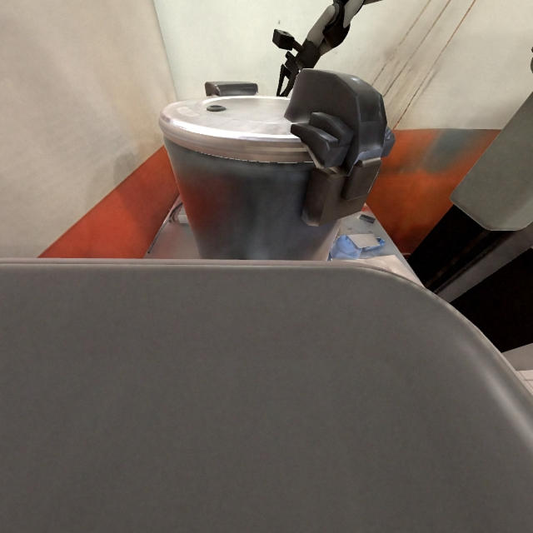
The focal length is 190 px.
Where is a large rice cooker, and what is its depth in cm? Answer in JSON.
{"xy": [269, 164], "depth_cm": 23.4}
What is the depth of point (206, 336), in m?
0.05
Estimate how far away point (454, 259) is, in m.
0.65
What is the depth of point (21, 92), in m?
0.28
